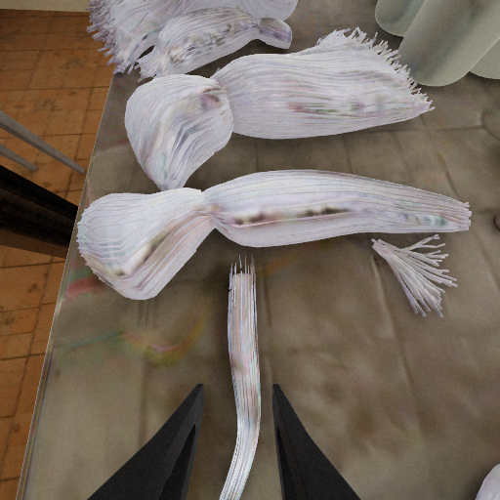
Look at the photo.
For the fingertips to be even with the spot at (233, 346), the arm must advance 1.4 centimeters.
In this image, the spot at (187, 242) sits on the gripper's left.
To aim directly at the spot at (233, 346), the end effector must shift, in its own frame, up.
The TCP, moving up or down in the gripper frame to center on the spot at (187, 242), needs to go 7.9 centimeters up.
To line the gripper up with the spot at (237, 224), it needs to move 0.1 centimeters left.
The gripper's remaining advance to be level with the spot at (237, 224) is 2.5 centimeters.
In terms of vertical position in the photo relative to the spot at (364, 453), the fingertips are further up.
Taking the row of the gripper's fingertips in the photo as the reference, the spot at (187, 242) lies above it.
